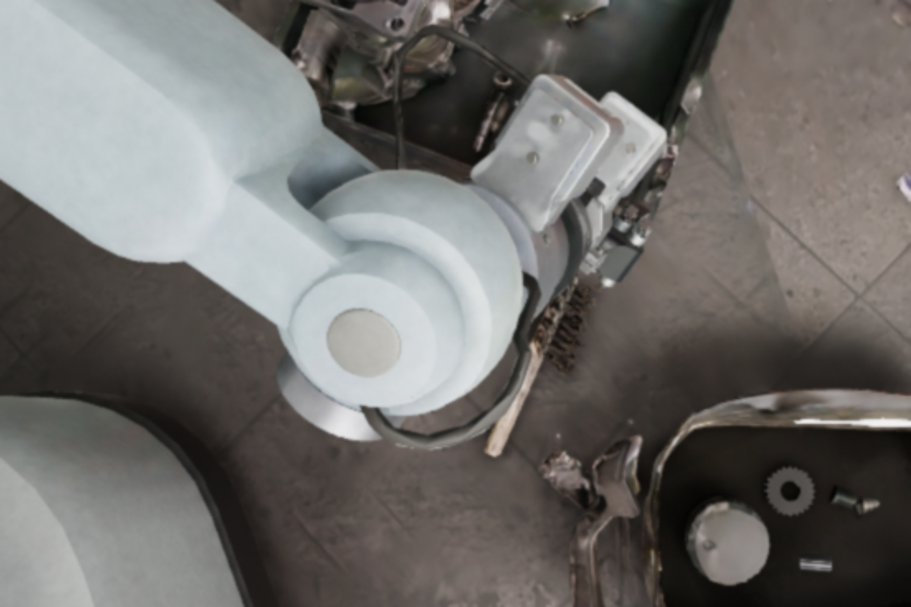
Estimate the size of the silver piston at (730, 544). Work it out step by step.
Real span ~ 6.7 cm
Opposite edges: (694, 508), (758, 572)
Span in pixels = sqrt((758 - 694)**2 + (572 - 508)**2) = 91 px
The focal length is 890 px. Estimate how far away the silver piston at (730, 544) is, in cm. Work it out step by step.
Depth = focal length * real span / span in pixels = 890 * 6.7 / 91 = 65.5 cm
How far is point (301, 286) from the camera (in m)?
0.310
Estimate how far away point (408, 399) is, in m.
0.323
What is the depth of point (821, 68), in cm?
78.7
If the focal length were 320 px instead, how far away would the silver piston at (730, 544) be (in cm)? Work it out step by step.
Depth = focal length * real span / span in pixels = 320 * 6.7 / 91 = 23.6 cm
